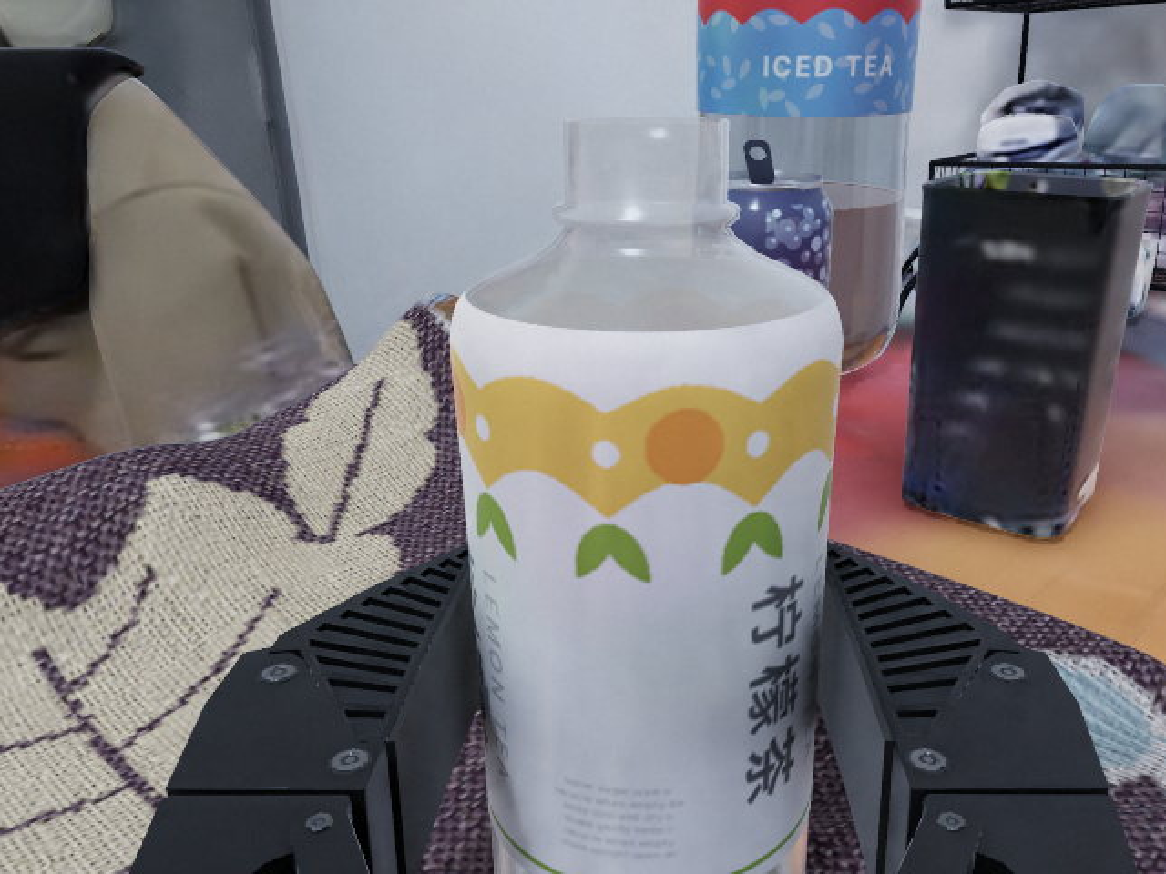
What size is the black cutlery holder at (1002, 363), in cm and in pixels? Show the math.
True span ≈ 14.0 cm
Opposite edges: (1013, 533), (1038, 173)
Span in pixels = √((1038 − 1013)² + (533 − 173)²) = 361 px
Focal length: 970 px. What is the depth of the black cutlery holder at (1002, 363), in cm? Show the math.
Depth = focal length × true span / span in pixels = 970 × 14.0 / 361 = 37.6 cm
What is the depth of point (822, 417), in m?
0.148
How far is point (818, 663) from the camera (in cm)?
17.4
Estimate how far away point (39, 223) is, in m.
0.670
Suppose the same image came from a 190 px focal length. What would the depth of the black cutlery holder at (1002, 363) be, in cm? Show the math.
Depth = focal length × true span / span in pixels = 190 × 14.0 / 361 = 7.4 cm
